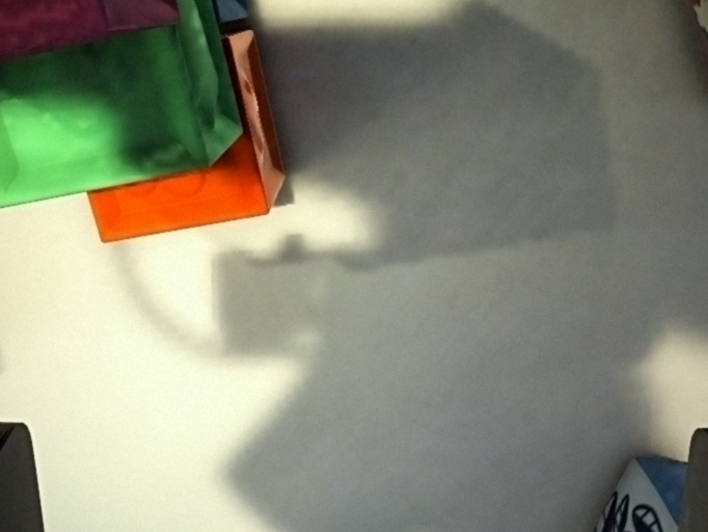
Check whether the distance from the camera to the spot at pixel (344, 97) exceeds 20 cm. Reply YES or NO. YES
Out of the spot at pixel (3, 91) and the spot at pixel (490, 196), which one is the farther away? the spot at pixel (490, 196)
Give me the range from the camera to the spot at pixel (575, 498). 34 cm
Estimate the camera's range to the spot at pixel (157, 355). 33 cm
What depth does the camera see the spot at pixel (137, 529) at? 35 cm
